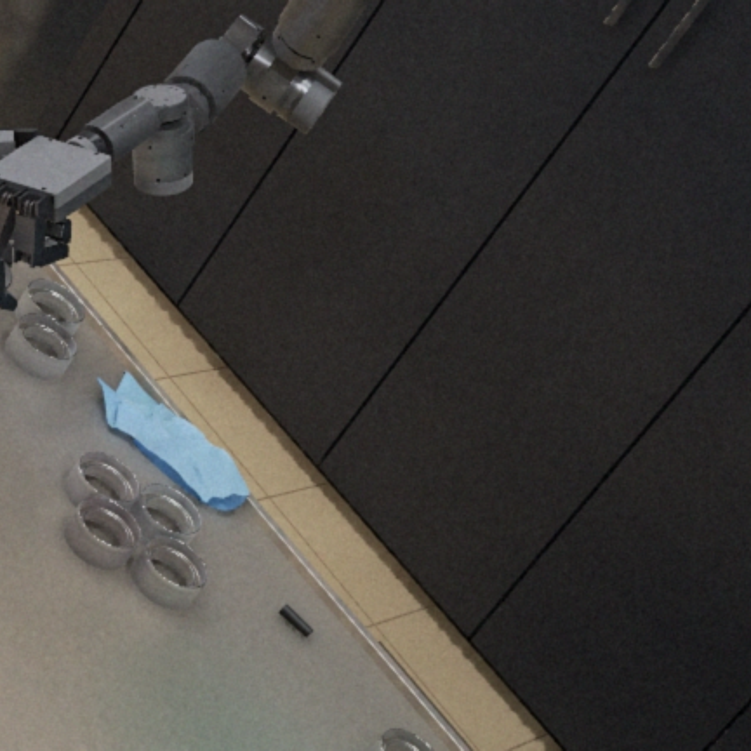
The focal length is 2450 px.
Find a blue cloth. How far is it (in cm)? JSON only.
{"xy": [212, 473], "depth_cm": 257.4}
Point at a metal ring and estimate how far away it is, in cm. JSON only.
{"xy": [179, 598], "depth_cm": 240.3}
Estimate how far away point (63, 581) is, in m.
2.358
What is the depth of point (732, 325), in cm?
367.9
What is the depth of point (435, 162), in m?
3.971
